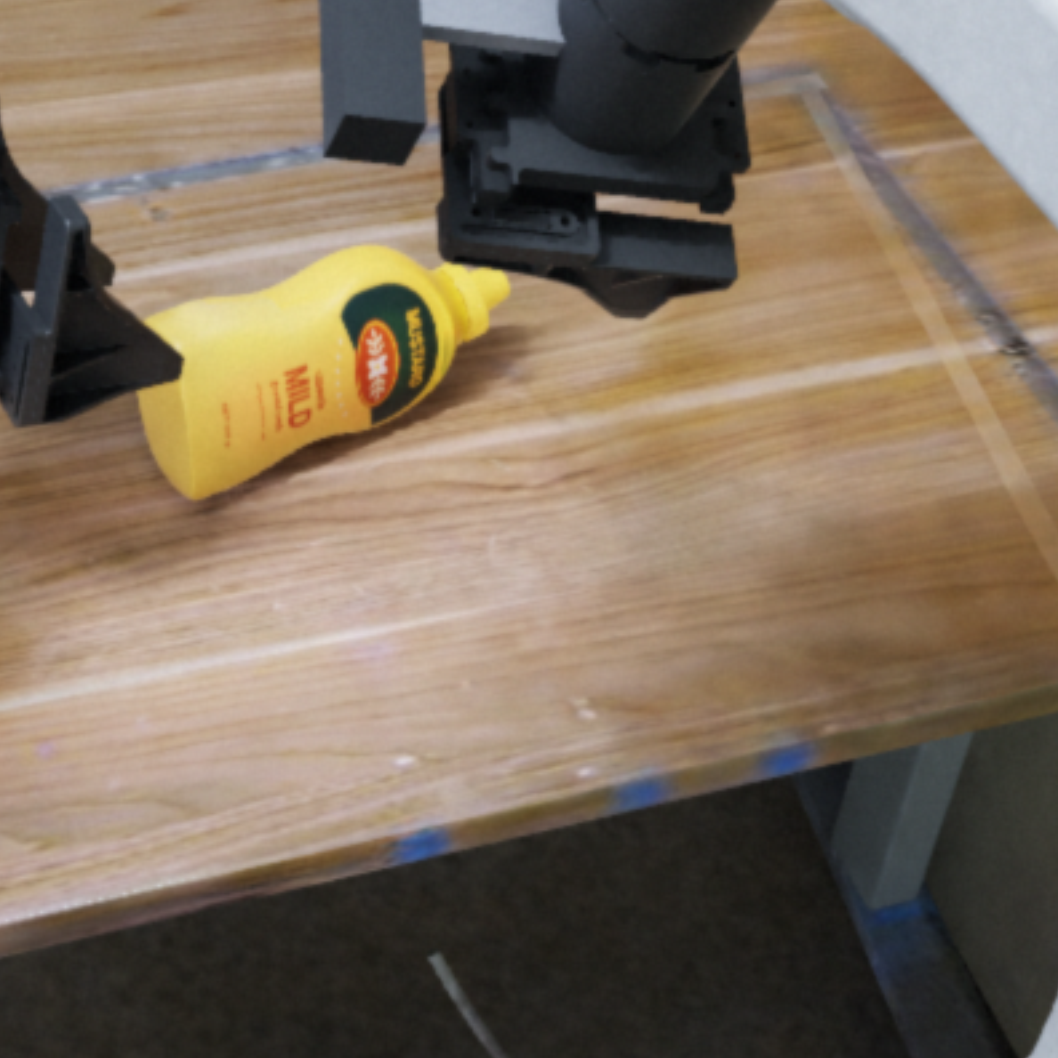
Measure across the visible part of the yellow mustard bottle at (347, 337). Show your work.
Actual size ≈ 17.0 cm
Endpoints: (141, 421), (460, 293)
Apparent size = √((460 - 141)² + (421 - 293)²) = 344 px
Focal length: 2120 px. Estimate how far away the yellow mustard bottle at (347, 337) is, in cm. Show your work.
Distance = focal length · actual size / apparent size = 2120 · 17.0 / 344 = 104.8 cm
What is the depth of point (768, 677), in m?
0.965
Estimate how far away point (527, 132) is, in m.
0.669
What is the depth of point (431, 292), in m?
1.043
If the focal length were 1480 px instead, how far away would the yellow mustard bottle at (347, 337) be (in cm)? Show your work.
Distance = focal length · actual size / apparent size = 1480 · 17.0 / 344 = 73.1 cm
